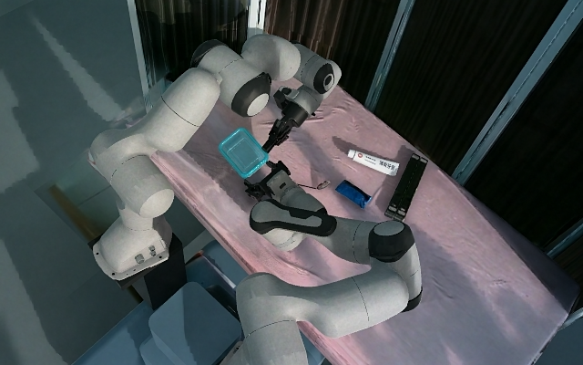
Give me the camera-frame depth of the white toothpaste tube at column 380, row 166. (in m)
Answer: 1.79
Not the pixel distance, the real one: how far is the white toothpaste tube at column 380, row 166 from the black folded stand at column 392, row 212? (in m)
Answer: 0.18
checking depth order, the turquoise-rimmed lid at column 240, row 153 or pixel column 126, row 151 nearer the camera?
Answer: pixel column 126, row 151
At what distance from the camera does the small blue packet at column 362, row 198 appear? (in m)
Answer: 1.69
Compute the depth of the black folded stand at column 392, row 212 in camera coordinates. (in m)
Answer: 1.69
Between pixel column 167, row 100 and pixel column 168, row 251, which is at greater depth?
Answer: pixel column 168, row 251
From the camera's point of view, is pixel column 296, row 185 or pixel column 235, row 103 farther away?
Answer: pixel column 296, row 185
